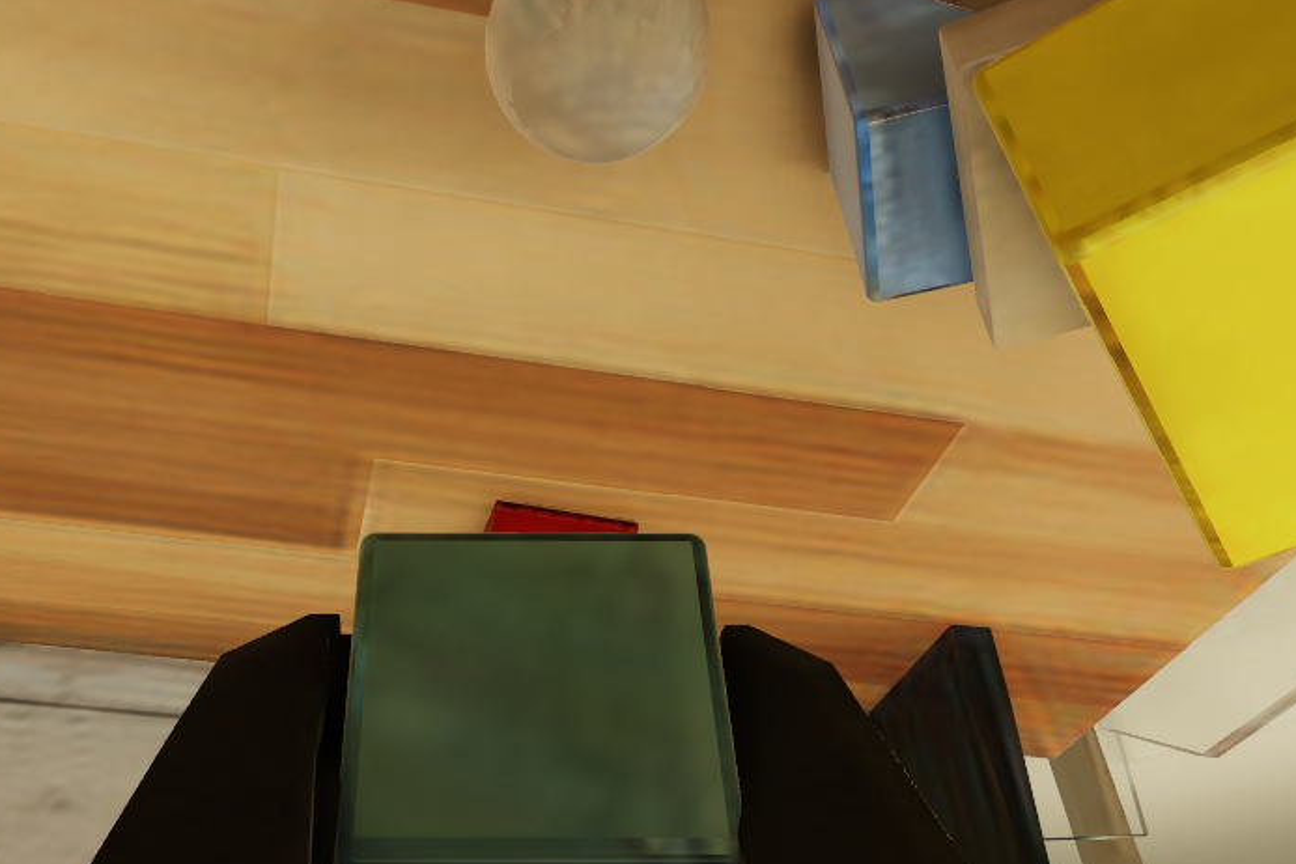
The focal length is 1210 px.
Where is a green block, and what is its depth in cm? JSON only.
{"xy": [587, 689], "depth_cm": 9.4}
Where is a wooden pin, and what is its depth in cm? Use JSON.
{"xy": [613, 60], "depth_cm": 9.8}
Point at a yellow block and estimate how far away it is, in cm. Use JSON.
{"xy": [1261, 239], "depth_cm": 10.3}
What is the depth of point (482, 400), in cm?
21.3
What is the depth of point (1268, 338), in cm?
11.1
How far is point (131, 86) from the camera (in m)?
0.166
